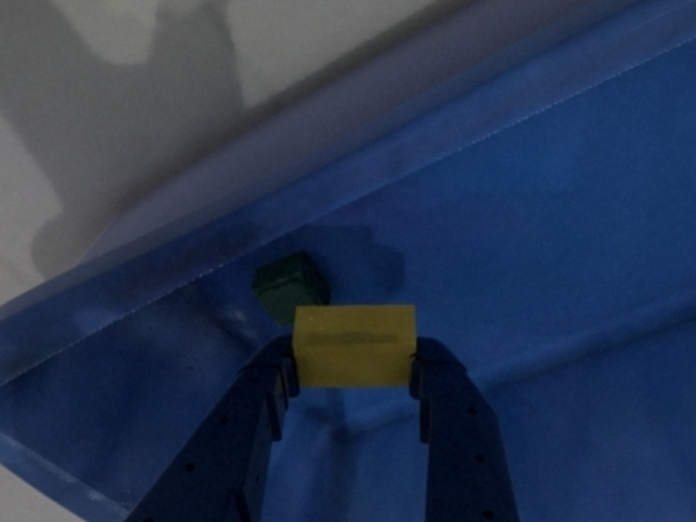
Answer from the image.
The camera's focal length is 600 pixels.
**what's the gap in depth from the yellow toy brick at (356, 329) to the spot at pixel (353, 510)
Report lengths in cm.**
8.0 centimetres.

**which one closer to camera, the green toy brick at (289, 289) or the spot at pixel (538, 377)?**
The green toy brick at (289, 289), it seems.

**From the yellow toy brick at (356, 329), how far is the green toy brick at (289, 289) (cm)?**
I'd say 4.8 centimetres.

